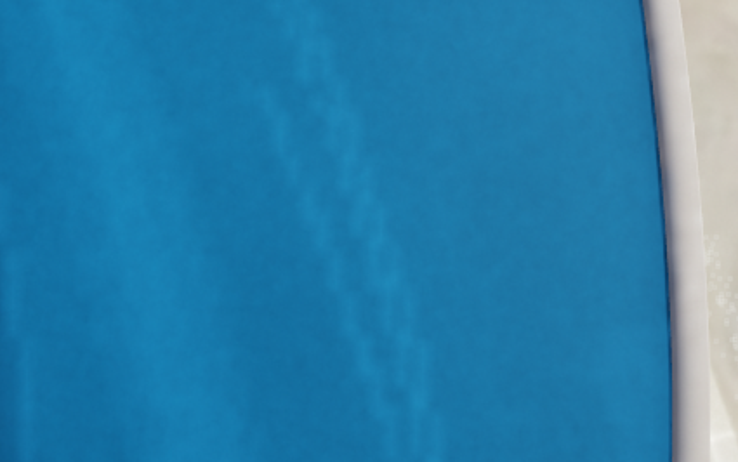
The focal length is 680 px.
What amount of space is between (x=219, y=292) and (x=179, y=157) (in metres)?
0.015

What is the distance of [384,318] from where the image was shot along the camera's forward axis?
0.073 metres

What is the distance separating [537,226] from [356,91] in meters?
0.024

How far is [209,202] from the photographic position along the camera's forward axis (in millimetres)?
72

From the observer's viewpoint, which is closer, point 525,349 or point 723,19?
point 525,349

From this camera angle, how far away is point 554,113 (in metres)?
0.076

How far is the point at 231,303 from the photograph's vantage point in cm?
7.2

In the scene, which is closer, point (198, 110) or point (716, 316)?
point (198, 110)

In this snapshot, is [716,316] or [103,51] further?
[716,316]

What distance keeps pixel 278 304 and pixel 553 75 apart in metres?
0.039

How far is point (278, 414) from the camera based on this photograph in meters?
0.073

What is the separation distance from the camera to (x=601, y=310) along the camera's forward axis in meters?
0.076

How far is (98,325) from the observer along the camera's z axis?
0.072 m

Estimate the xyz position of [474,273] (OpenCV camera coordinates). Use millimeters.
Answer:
(11, 4, 74)

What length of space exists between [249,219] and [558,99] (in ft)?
0.119

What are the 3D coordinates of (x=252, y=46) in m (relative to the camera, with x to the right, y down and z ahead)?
(-0.013, -0.020, 0.072)

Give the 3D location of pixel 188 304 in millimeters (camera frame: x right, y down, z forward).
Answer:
(-20, 8, 72)

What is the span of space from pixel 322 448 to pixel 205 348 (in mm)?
16

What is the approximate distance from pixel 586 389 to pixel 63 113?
0.064 metres

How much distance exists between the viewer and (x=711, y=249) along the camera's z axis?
0.425 ft

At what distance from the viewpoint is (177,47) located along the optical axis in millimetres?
72
